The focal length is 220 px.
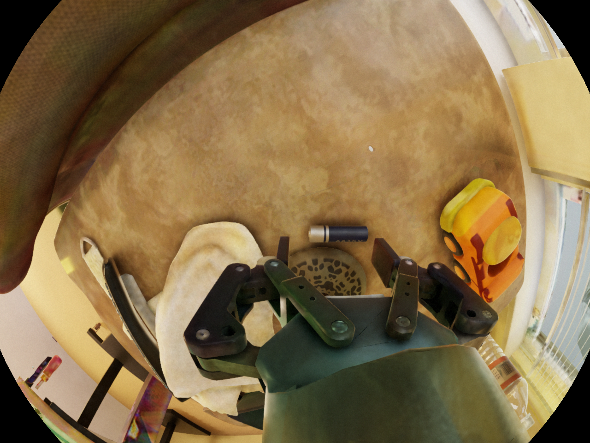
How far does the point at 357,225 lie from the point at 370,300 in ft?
0.33

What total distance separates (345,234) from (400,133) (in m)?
0.10

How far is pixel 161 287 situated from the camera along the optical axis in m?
0.21

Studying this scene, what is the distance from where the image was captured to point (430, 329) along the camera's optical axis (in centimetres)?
7.2

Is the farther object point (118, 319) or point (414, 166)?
point (118, 319)

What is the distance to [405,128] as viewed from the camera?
164mm

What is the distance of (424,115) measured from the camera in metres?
0.16

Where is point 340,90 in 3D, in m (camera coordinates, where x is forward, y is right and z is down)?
(0.156, 0.037, -0.107)

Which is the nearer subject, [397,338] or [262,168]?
[397,338]

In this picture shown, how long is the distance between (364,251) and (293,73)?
16.9cm

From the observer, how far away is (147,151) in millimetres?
169

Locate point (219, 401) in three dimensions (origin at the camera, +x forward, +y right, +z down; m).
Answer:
(0.176, -0.082, 0.196)

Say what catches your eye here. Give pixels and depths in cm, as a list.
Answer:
- battery (328, 233): 17.8 cm
- orange toy car (488, 219): 13.8 cm
- black remote control (128, 312): 18.1 cm

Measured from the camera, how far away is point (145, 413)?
306 mm

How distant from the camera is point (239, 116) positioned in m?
0.16

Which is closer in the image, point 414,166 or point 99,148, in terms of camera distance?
point 414,166

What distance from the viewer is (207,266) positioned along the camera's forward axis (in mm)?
185

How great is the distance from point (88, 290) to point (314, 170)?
14.52 inches
